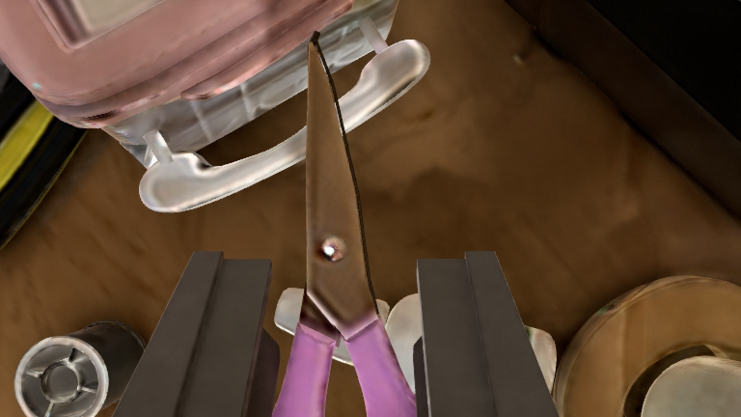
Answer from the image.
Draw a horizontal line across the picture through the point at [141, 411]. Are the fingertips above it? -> yes
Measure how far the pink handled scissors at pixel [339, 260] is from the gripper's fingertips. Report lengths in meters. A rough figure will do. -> 0.01 m
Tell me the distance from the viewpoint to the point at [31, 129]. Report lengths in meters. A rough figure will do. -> 0.22 m
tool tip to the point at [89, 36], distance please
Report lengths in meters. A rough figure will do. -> 0.08 m
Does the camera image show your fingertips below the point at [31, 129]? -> yes
